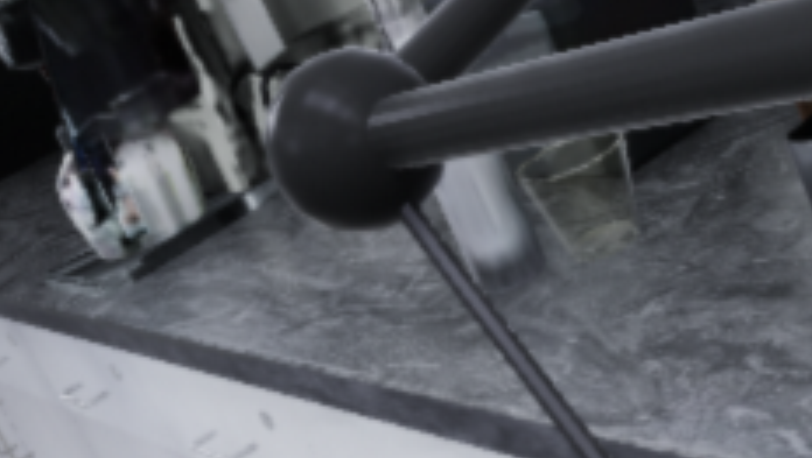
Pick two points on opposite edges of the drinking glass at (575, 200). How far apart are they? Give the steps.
Actual span: about 7.7 cm
Edge pixels: (535, 207), (633, 191)
Span in the image = sqrt((633 - 535)^2 + (207 - 191)^2) = 99 px
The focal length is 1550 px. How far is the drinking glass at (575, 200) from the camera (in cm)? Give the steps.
Distance from the camera = focal length * actual span / span in the image = 1550 * 7.7 / 99 = 120.6 cm
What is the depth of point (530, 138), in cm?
27.4
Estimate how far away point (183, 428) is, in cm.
170.9
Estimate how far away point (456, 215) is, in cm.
121.7
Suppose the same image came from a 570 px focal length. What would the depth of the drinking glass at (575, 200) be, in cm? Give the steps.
Distance from the camera = focal length * actual span / span in the image = 570 * 7.7 / 99 = 44.3 cm
